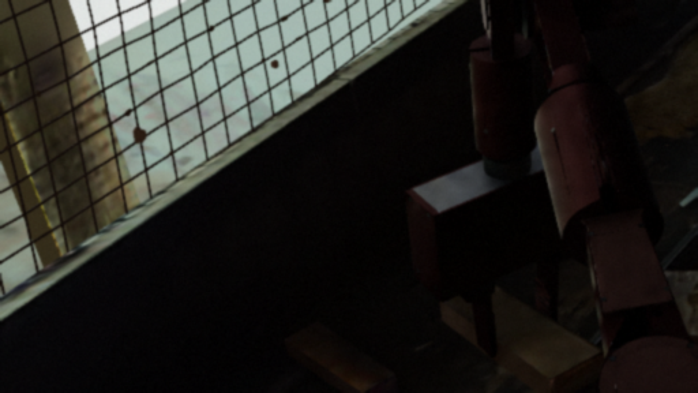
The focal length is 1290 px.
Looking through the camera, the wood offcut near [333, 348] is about 127.7 centimeters away.
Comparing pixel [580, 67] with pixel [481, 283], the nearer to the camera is pixel [580, 67].
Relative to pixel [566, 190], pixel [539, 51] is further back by 14.9 centimeters.
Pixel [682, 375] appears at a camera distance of 65.0 centimeters.
